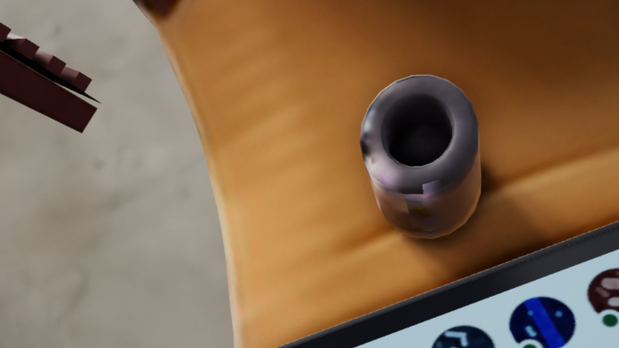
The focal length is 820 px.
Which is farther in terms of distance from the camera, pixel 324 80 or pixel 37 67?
pixel 324 80

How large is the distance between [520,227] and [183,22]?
103 mm

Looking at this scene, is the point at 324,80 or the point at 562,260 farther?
the point at 324,80

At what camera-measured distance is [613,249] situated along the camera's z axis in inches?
5.26

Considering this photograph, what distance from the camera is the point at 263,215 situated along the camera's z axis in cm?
18.0

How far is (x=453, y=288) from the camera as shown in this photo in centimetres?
13.7

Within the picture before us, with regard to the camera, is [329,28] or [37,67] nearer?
[37,67]

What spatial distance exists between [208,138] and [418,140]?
5.8 cm

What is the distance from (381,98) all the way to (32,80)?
0.067 meters

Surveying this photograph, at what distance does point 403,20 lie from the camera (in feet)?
0.625

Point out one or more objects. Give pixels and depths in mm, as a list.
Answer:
- socket (406,164): 159 mm

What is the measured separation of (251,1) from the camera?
0.205 m

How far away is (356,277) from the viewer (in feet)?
0.533

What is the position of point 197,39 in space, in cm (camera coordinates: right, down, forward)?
(-2.8, -3.4, 20.8)

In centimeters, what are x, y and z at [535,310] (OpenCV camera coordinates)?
(3.6, 2.2, 13.0)

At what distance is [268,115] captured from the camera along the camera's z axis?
191mm

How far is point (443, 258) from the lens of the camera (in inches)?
6.28

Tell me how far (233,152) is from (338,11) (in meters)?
0.042
